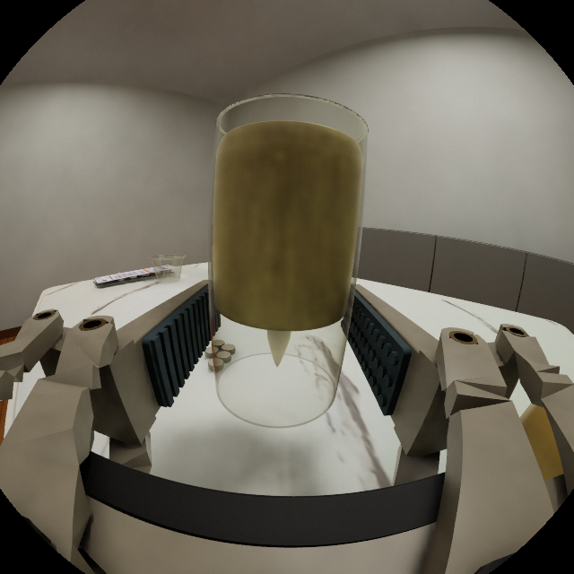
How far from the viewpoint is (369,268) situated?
3.525ft

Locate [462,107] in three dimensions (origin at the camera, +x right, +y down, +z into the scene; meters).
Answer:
(1.041, -1.068, 0.877)

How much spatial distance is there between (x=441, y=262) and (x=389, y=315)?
3.250 feet

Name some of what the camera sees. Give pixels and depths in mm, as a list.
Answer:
- white battery card pack (145, 273): 408 mm
- cream led candle (314, 228): 57 mm
- clear plastic cup (164, 271): 384 mm

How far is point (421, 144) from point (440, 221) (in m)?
0.488

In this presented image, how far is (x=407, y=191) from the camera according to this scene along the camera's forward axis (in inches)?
49.96

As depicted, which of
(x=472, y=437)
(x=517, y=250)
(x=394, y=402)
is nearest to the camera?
(x=472, y=437)

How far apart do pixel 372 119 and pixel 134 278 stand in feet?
5.499

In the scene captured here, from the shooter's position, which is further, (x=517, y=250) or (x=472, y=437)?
(x=517, y=250)

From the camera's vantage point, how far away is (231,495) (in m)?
0.015

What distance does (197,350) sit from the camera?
0.239 ft

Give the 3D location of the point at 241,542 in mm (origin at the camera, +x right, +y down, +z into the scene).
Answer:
(-3, 20, 11)

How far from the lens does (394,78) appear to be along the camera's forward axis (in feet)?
3.586

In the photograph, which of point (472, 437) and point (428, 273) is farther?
point (428, 273)

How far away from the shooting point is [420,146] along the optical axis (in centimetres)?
114.1

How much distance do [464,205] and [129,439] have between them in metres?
1.527

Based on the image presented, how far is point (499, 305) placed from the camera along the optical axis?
2.262ft

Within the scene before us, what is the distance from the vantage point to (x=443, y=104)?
0.951m
